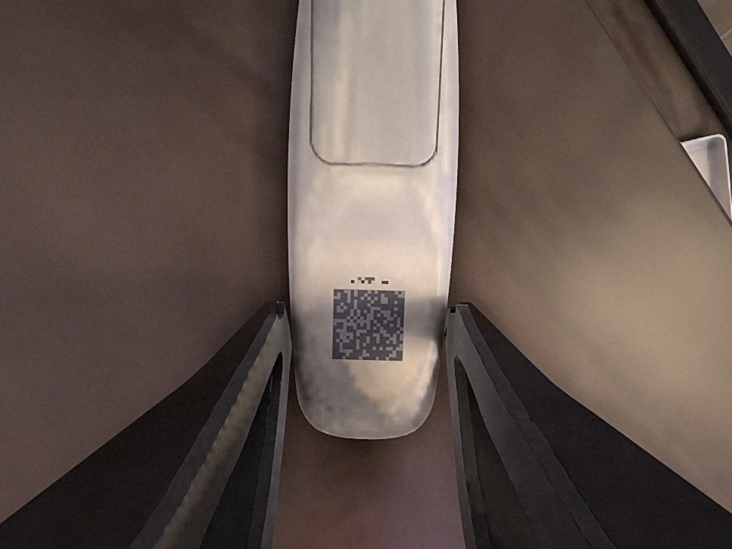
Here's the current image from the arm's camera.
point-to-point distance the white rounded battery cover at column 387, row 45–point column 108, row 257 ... 9.0 cm
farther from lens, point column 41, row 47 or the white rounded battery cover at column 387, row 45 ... Point column 41, row 47
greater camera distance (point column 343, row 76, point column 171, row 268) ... Point column 171, row 268
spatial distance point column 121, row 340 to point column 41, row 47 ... 7.8 cm
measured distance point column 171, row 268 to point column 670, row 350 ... 14.1 cm
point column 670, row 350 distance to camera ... 11.8 cm
